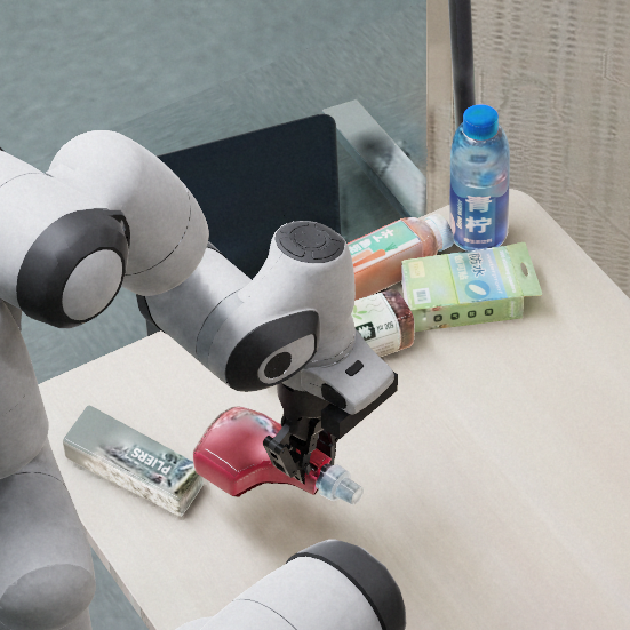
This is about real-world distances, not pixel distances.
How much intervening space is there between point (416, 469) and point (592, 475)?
195mm

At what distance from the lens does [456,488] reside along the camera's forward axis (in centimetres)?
286.0

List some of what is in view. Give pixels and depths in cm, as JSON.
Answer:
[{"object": "rectangular box", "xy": [94, 429], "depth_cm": 289.6}, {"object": "light green box", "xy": [437, 282], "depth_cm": 302.7}, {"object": "blue drink bottle", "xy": [475, 160], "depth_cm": 300.4}]

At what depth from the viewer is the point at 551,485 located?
2859mm

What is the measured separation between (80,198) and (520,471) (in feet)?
2.792

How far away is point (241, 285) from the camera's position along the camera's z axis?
8.327 ft

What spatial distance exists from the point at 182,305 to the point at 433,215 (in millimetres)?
629

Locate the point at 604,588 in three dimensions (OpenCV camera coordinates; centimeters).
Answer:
(30.9, 29.2, 275.8)

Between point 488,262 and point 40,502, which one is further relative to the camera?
point 488,262

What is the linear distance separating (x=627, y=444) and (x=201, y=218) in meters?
0.754

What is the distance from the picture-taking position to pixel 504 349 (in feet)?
9.853

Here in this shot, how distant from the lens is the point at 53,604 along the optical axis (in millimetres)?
2322

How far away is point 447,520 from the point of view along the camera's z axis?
2.829 m

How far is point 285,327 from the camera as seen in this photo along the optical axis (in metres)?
2.511

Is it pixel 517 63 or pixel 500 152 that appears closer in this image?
pixel 500 152

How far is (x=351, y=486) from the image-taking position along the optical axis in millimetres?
2741

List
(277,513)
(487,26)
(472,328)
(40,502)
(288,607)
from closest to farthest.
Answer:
(288,607) → (40,502) → (277,513) → (472,328) → (487,26)

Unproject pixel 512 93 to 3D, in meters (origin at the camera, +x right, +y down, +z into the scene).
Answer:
(0.277, -0.311, 3.628)
